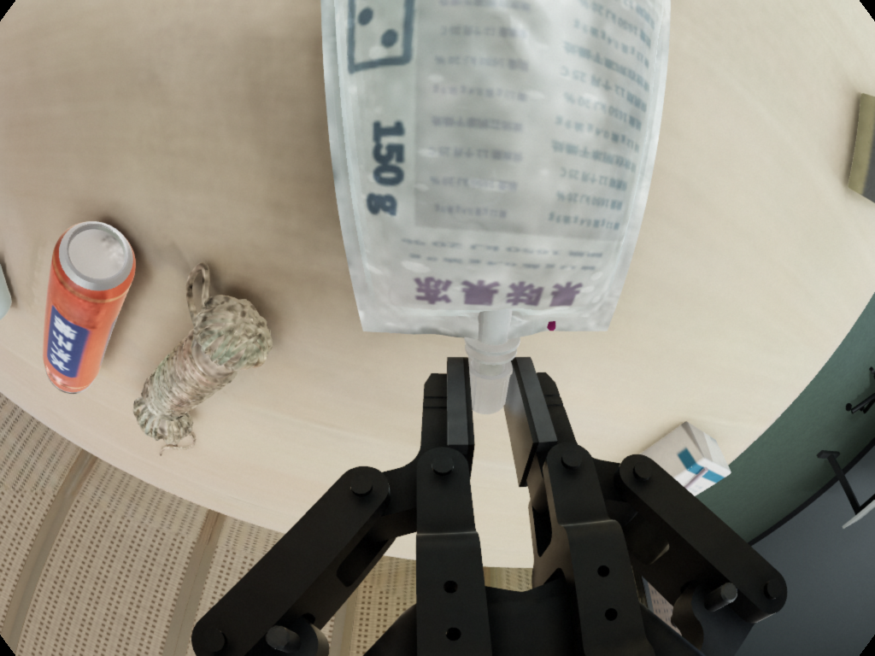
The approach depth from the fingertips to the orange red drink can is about 1.2 inches.
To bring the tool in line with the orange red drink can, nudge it left.
